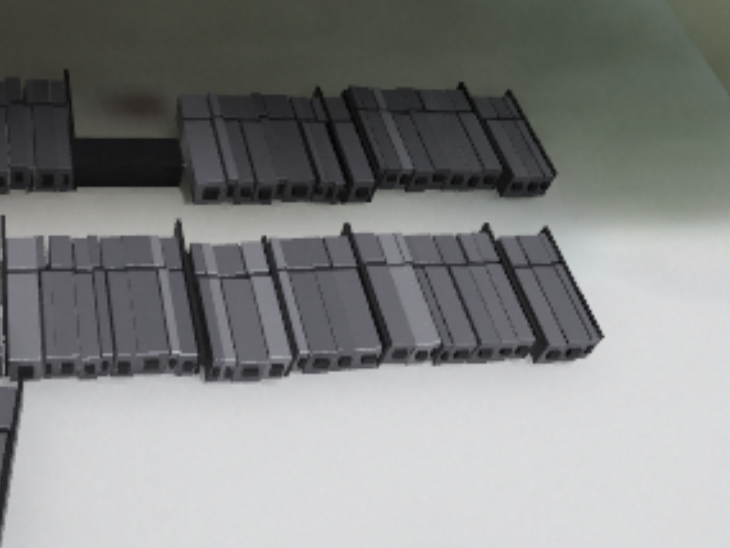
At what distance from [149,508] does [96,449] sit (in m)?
0.01

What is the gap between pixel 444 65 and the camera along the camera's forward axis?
0.20m

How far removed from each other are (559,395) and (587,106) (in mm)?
80

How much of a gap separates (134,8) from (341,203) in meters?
0.07

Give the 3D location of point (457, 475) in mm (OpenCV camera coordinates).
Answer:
(13, 29, 137)

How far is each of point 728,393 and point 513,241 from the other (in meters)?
0.04

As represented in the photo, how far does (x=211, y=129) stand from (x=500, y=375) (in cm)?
6.4

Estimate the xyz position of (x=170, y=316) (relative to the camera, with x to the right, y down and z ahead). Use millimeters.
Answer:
(-28, 6, 131)

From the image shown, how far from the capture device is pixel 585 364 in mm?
158

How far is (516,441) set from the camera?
14.4 centimetres

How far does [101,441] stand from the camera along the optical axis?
4.78 inches

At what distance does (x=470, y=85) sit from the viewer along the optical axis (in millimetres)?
201

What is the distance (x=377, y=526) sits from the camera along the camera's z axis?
127 millimetres

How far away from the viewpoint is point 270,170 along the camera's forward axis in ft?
0.51

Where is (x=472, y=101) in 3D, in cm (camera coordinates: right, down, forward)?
(2.0, -3.4, 18.5)

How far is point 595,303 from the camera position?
0.17 meters

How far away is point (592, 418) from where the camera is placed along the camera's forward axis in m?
0.15

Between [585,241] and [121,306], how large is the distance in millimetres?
90
